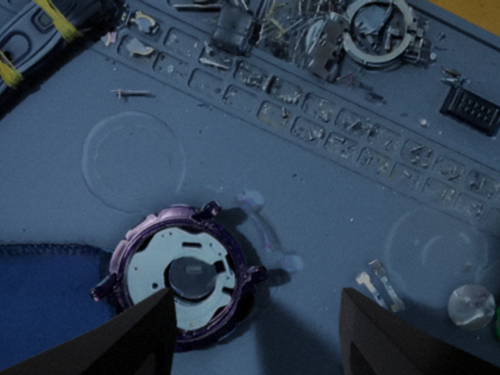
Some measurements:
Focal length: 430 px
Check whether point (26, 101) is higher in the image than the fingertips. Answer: yes
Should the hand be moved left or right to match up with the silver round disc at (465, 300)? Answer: right
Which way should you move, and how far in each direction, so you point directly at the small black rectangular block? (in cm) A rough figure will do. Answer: right 8 centimetres and up 4 centimetres
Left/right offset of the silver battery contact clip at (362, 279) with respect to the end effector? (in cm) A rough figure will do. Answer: right 4 centimetres
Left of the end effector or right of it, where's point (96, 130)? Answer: left
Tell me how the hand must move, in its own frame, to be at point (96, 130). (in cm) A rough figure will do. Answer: left 6 centimetres, up 3 centimetres and forward 7 centimetres
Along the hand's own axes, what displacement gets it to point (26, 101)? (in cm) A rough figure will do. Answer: left 9 centimetres, up 4 centimetres and forward 7 centimetres
